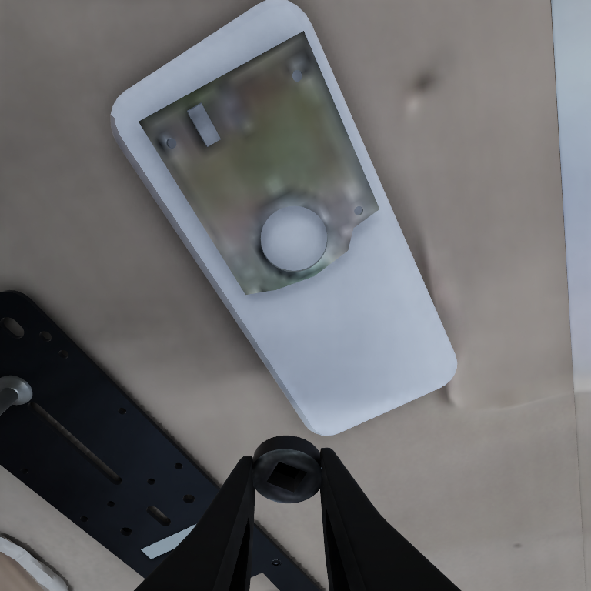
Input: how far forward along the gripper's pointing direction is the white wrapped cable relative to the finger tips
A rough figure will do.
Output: Around 0.06 metres.
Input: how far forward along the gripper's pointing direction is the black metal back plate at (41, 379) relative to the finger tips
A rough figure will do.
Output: Around 0.06 metres.
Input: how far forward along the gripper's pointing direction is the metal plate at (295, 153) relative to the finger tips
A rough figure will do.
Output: Around 0.03 metres.
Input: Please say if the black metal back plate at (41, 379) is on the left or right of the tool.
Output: Left.
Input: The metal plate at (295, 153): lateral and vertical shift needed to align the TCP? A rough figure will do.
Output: Right by 0.00 metres, up by 0.08 metres.
